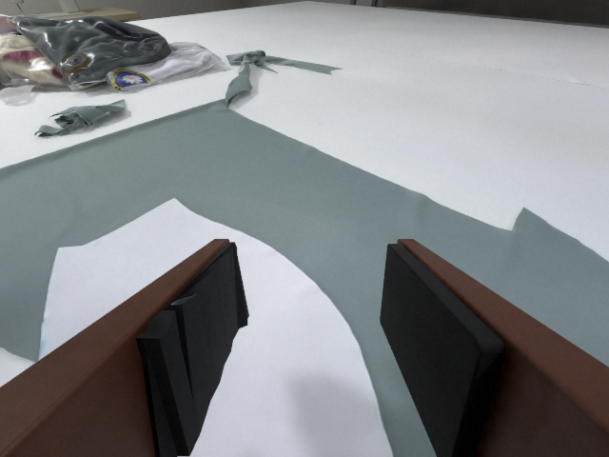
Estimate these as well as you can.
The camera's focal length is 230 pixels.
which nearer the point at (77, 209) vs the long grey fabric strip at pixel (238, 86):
the point at (77, 209)
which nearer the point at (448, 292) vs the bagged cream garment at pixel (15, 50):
the point at (448, 292)
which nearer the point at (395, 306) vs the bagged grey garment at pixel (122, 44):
the point at (395, 306)
